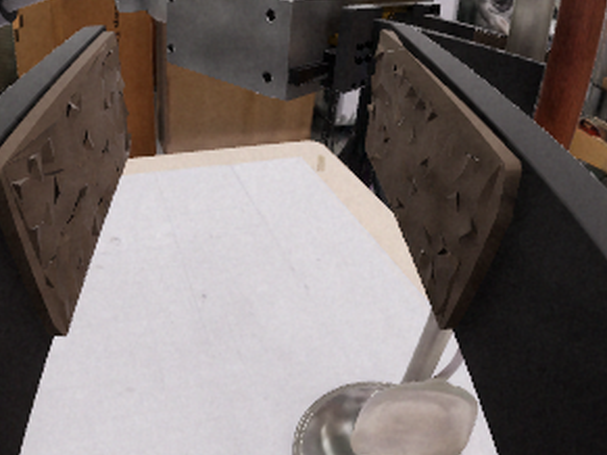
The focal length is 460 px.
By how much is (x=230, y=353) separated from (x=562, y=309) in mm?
435

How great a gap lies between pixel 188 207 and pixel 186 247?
0.094 meters

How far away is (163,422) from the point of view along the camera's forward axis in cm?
36.6

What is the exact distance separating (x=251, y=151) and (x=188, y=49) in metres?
0.660

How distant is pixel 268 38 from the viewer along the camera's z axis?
0.573 feet

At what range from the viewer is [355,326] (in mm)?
491

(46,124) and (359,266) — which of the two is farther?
(359,266)

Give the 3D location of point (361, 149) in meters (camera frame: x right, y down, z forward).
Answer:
(0.219, -0.287, 1.671)

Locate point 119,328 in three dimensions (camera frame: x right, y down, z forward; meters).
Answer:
(-0.189, 0.110, 0.446)

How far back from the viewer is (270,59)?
0.179 metres

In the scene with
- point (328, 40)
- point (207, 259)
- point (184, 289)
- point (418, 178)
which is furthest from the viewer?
point (207, 259)

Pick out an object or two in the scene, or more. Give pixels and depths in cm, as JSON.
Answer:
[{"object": "wooden-handled utensil", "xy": [555, 99], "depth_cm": 13.6}]

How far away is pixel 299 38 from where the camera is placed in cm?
17.3

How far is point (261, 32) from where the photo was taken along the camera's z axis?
0.175 metres

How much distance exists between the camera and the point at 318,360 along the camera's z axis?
0.448 metres

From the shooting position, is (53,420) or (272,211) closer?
(53,420)

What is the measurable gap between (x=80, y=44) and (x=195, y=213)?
58.9 cm

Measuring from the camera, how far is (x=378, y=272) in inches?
22.46
